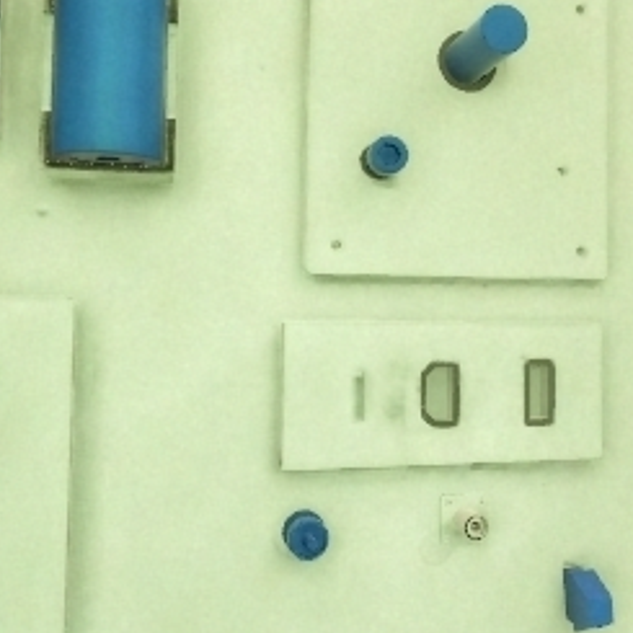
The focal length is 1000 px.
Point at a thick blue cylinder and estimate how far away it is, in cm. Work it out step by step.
Position in the image: (109, 96)
Opposite edges: (54, 61), (164, 65)
Size in the image = √((164 − 54)² + (65 − 61)²) = 110 px
True size ≈ 3.2 cm
Depth = focal length × true size / size in the image = 1000 × 3.2 / 110 = 29.1 cm
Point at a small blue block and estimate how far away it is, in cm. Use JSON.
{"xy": [590, 611], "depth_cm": 34.1}
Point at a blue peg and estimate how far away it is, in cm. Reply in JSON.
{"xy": [484, 42], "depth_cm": 31.6}
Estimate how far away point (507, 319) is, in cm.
36.5
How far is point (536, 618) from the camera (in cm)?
36.2
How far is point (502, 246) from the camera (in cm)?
35.7
